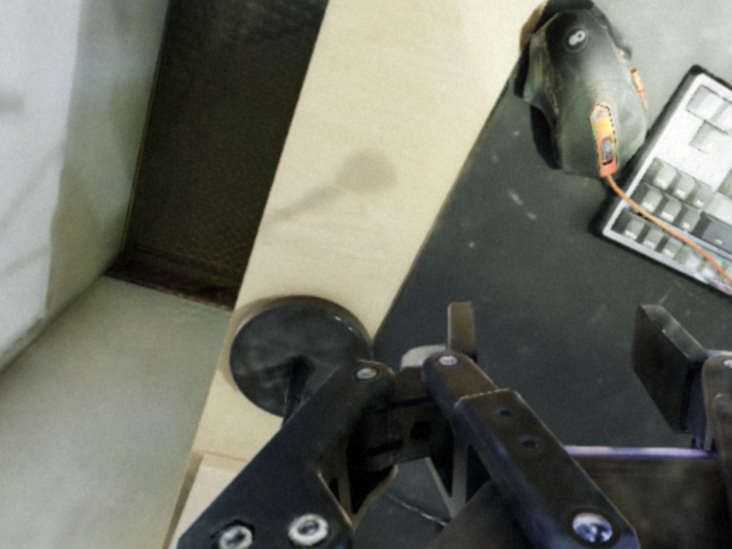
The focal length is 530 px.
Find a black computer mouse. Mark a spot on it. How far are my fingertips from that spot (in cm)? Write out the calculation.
Where the fingertips would meet: at (552, 329), depth ≈ 16.9 cm
Black computer mouse: at (587, 80), depth ≈ 34.4 cm
Forward = object depth − fingertip depth = 34.4 − 16.9 = 17.5 cm
Right of the fingertips ≈ 6.4 cm
Down from the fingertips ≈ -14.0 cm
Distance = √(forward² + right² + down²) = √(17.5² + 6.4² + (-14.0)²) = 23.3 cm
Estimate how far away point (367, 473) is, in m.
0.118
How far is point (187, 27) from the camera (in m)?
1.042
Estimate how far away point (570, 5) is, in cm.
36.2
